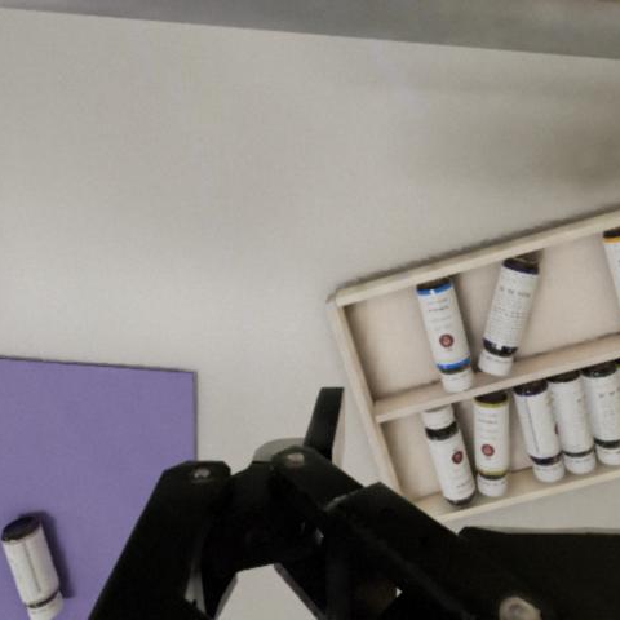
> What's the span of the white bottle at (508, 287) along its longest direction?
6.5 centimeters
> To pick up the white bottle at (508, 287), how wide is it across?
2.4 centimeters
